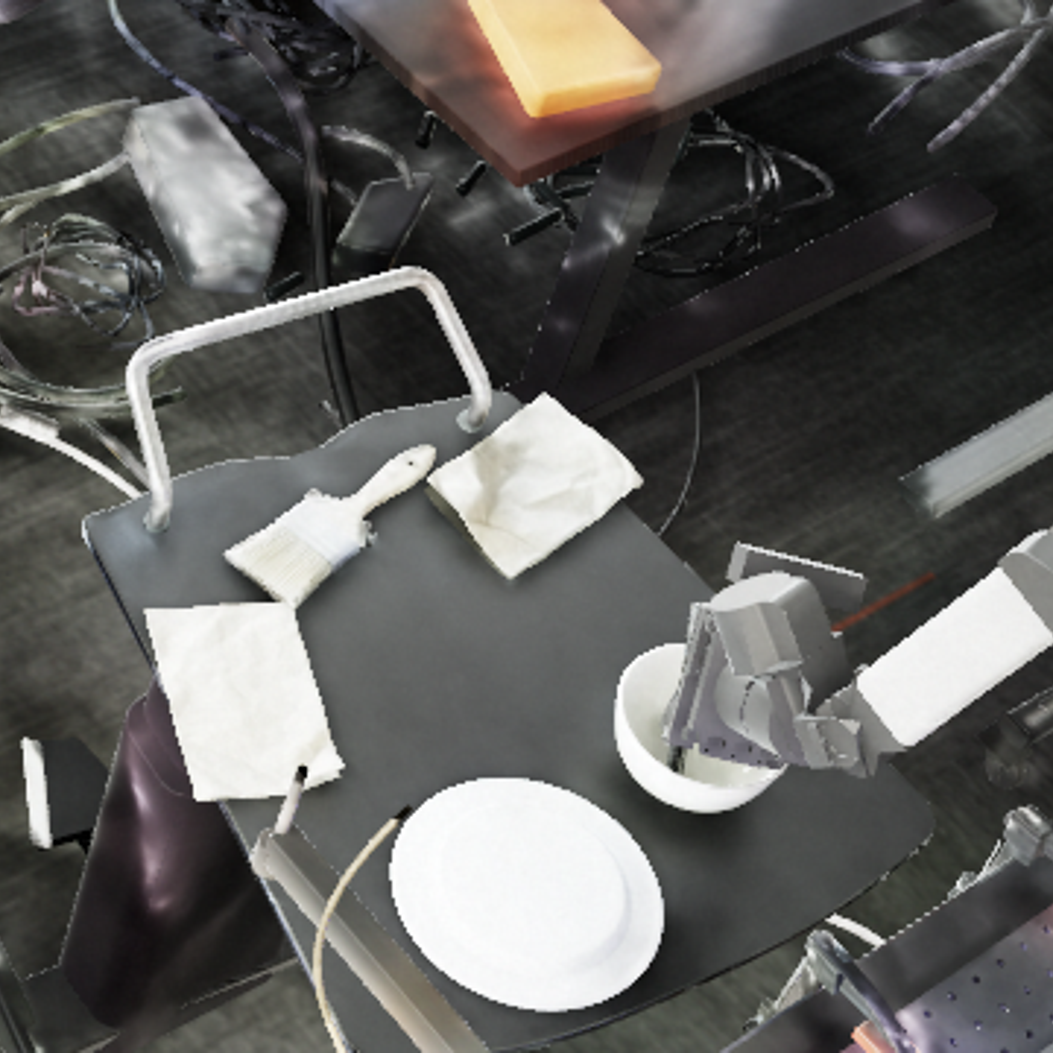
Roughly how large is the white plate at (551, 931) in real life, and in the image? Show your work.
True size ≈ 19.2 cm
Opposite edges: (401, 830), (651, 956)
Size in the image = √((651 - 401)² + (956 - 830)²) = 280 px
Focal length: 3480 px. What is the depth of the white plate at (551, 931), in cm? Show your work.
Depth = focal length × true size / size in the image = 3480 × 19.2 / 280 = 238.6 cm
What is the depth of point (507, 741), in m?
2.475
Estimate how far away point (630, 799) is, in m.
2.470
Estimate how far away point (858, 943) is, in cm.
335.3
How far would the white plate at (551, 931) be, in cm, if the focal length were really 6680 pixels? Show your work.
Depth = focal length × true size / size in the image = 6680 × 19.2 / 280 = 458.1 cm
